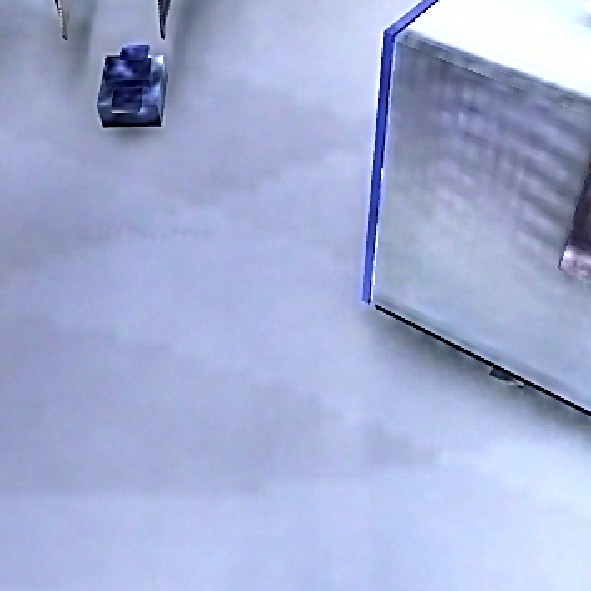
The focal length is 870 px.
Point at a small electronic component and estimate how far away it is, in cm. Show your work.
Pixel: (124, 77)
Edge pixels: (100, 86), (166, 86)
Span in pixels = 166 - 100 = 66 px
True span ≈ 2.1 cm
Distance from the camera = focal length × true span / span in pixels = 870 × 2.1 / 66 = 27.7 cm
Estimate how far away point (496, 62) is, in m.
0.157
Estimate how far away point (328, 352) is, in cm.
23.0
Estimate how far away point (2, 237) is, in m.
0.254
